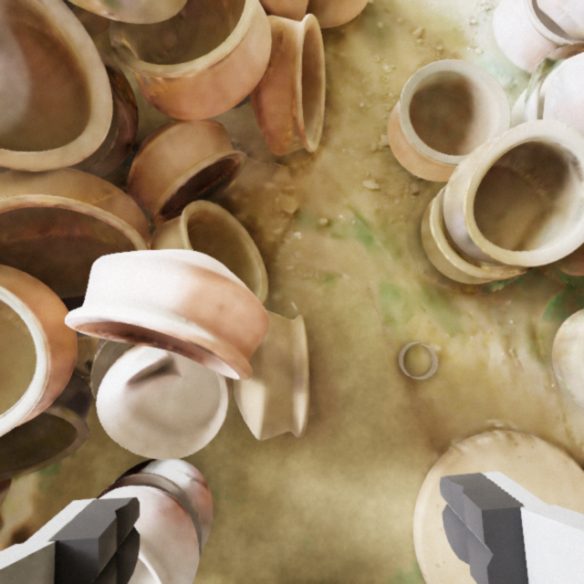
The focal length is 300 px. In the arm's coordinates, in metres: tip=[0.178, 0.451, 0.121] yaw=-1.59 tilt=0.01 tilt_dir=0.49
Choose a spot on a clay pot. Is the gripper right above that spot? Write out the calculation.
Clay pot: at (213, 310)
Spot straight below the gripper: (287, 379)
Error right in the picture ≈ -0.041 m
Error up in the picture ≈ 0.059 m
Picture right, in the arm's axes = (cos(yaw), sin(yaw)) = (cos(-1.59), sin(-1.59)) = (-0.019, -1.000)
Picture up, in the arm's axes = (-sin(yaw), cos(yaw)) = (1.000, -0.019)
Move = error right · picture right + error up · picture up = -0.041 · (-0.019, -1.000) + 0.059 · (1.000, -0.019) = (0.060, 0.040) m
Goal = tip + move = (0.178, 0.451) + (0.060, 0.040) = (0.238, 0.491) m
Distance to move = √(0.060² + 0.040²) = 0.072 m
Lined up (within 0.02 m)? 0.072 ≥ 0.02, so no
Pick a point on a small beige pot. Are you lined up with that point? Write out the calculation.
Small beige pot: at (492, 205)
Spot straight below the gripper: (287, 379)
Error right in the picture ≈ 0.250 m
Error up in the picture ≈ 0.175 m
Picture right, in the arm's axes = (cos(yaw), sin(yaw)) = (cos(-1.59), sin(-1.59)) = (-0.019, -1.000)
Picture up, in the arm's axes = (-sin(yaw), cos(yaw)) = (1.000, -0.019)
Move = error right · picture right + error up · picture up = 0.250 · (-0.019, -1.000) + 0.175 · (1.000, -0.019) = (0.170, -0.253) m
Goal = tip + move = (0.178, 0.451) + (0.170, -0.253) = (0.348, 0.198) m
Distance to move = √(0.170² + (-0.253)²) = 0.305 m
Lined up (within 0.02 m)? 0.305 ≥ 0.02, so no
